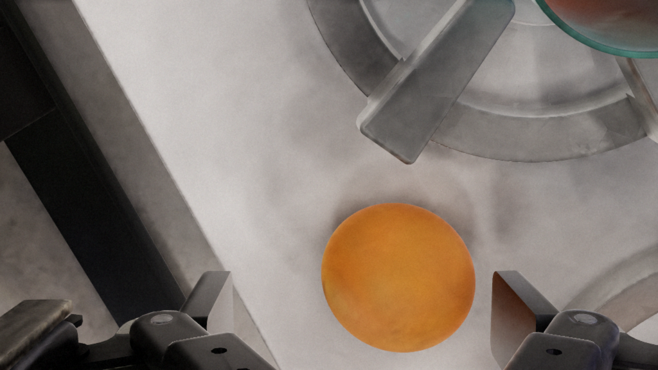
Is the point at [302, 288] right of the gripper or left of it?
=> Left.
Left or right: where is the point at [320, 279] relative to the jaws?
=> Left.
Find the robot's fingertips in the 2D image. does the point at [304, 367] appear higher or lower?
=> Lower.
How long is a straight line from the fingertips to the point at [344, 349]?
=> Around 0.05 metres.
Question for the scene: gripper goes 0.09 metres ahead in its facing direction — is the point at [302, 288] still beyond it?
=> No.
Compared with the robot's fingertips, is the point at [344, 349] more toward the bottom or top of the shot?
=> Bottom.
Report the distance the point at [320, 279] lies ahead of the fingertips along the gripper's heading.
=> Around 0.03 metres.
